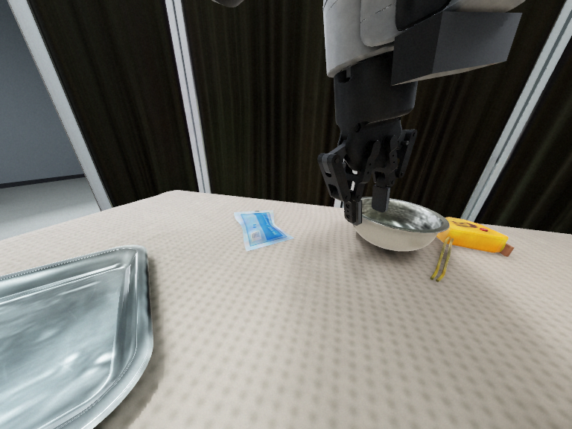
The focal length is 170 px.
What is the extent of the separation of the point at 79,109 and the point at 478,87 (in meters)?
1.40

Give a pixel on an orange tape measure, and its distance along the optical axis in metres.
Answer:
(463,232), 0.269 metres

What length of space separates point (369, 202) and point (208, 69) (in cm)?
66.2

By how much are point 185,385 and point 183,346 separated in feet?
0.09

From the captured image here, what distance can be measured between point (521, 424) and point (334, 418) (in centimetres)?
11.2

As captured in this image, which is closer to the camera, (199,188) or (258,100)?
(258,100)

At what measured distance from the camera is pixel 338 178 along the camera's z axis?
179 millimetres

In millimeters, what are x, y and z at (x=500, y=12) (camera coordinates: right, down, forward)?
(137, -129, 107)

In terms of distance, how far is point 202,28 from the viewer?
51.7cm

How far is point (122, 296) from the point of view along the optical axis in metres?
0.17

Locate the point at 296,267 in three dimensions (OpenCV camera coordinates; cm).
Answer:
(1.4, 7.0, 22.3)

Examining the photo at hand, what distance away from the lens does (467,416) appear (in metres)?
0.10

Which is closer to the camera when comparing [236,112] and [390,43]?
[390,43]

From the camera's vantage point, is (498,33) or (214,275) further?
(214,275)

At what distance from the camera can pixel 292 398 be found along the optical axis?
10.8cm

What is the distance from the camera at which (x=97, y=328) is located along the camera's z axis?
14.3cm

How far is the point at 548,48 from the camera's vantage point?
0.52 m

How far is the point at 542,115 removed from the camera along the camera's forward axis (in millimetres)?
557
